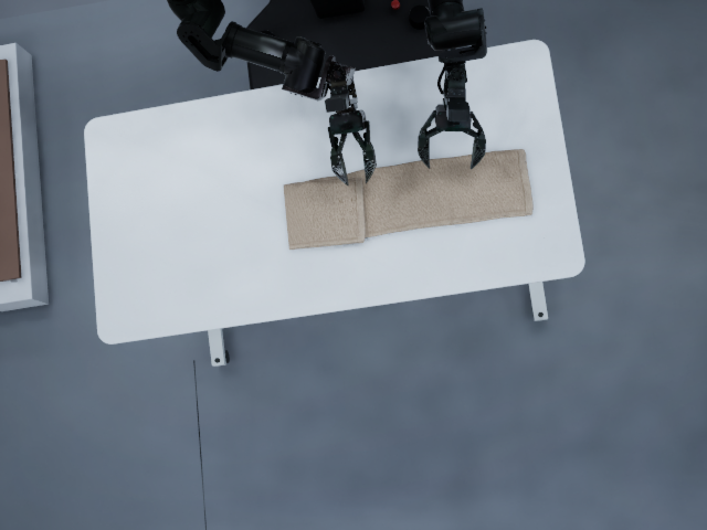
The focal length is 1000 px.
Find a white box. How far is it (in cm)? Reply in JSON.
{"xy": [33, 273], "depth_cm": 326.2}
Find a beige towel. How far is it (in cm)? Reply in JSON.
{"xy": [308, 211], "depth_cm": 242.2}
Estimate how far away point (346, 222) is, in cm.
240.0
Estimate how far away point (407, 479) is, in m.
3.049
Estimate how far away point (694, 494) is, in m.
2.910
